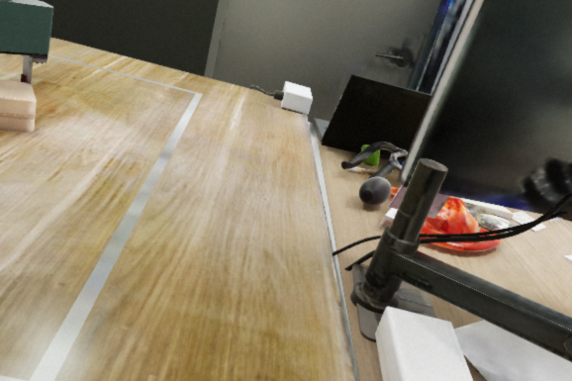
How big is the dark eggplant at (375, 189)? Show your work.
Actual size ≈ 5.3 cm
Edge pixels: (375, 177), (375, 205)
Size in the image = 205 - 177 = 28 px
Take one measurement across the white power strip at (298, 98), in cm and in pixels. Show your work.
Actual size ≈ 7.2 cm
Edge pixels: (284, 95), (311, 102)
Size in the image = √((311 - 284)² + (102 - 95)²) = 28 px
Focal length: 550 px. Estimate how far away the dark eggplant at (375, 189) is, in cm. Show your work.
Distance from the camera = focal length × actual size / size in the image = 550 × 5.3 / 28 = 104.1 cm
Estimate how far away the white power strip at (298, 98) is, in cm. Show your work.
Distance from the camera = focal length × actual size / size in the image = 550 × 7.2 / 28 = 141.4 cm
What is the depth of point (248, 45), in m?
2.603
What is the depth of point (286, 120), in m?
1.326
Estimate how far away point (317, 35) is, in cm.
258.6
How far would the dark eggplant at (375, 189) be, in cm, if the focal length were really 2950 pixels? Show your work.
Distance from the camera = focal length × actual size / size in the image = 2950 × 5.3 / 28 = 558.4 cm
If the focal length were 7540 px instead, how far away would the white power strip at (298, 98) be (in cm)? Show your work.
Distance from the camera = focal length × actual size / size in the image = 7540 × 7.2 / 28 = 1938.9 cm
